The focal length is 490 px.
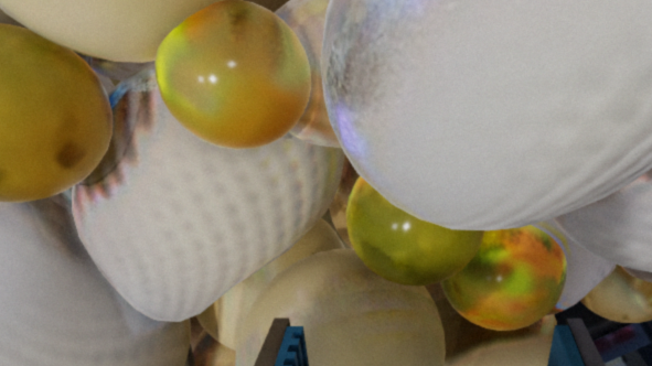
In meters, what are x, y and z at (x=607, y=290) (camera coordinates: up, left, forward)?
(-0.062, -0.161, 0.252)

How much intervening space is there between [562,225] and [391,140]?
0.335ft

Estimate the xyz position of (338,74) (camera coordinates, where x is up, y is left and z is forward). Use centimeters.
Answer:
(2.0, -0.3, 9.1)

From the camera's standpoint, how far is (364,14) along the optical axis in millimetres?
84

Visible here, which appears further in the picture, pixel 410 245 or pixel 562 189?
pixel 410 245

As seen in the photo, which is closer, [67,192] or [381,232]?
[381,232]

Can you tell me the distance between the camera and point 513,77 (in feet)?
0.232

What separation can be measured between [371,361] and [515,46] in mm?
124

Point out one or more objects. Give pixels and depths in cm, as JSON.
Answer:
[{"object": "small orange mandarin", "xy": [246, 67], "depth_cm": 14.1}]

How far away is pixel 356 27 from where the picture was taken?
0.282ft

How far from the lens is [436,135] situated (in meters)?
0.080

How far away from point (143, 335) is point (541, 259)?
0.160 meters

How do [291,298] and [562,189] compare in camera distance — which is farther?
[291,298]

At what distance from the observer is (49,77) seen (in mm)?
150

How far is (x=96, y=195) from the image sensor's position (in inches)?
7.20

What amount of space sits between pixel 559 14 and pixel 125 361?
0.196m

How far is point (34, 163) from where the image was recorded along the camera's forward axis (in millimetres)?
150

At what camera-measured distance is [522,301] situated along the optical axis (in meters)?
0.174
